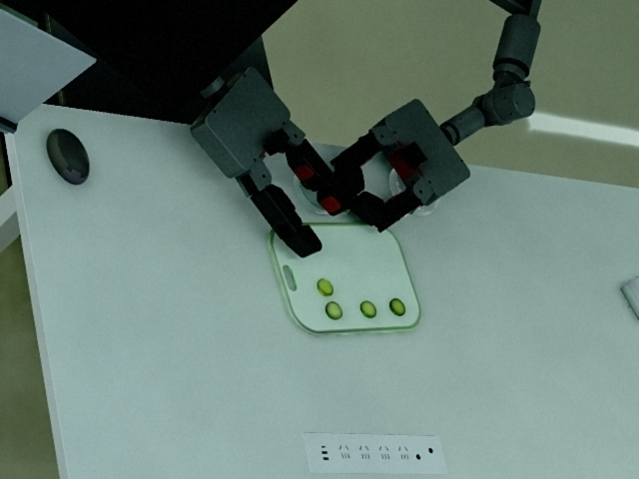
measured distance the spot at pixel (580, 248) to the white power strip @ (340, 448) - 0.83 m
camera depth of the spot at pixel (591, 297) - 3.62 m
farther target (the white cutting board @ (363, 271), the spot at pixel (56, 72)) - The white cutting board @ (363, 271)
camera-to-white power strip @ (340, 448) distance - 3.07 m
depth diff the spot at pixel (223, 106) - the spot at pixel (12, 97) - 0.42 m
